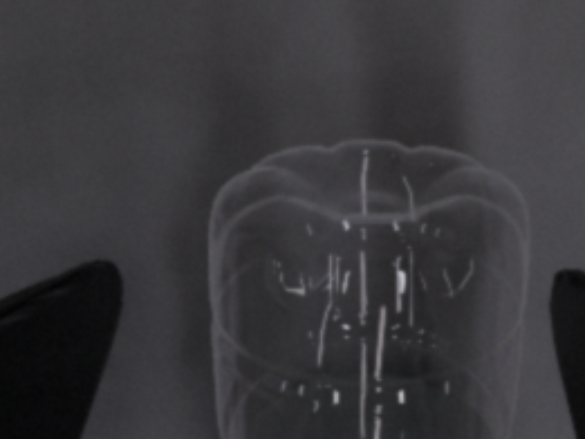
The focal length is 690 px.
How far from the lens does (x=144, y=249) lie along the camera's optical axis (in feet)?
0.59

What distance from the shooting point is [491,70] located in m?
0.16

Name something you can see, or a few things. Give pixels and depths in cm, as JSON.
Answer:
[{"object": "clear plastic bottle", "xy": [382, 310], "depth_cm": 11.2}]

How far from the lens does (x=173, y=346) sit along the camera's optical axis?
0.19 metres

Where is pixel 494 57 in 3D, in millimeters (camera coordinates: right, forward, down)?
(49, 160, -40)

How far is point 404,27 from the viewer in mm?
157

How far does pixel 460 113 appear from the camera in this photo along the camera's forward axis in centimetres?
16.6

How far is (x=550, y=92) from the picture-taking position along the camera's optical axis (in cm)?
16.4

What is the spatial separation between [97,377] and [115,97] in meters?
0.06

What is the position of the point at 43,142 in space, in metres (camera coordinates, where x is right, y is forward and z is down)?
(-0.054, 0.167, -0.018)

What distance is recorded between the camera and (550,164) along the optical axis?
0.17 m

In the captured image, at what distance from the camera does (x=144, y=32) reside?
0.16 meters
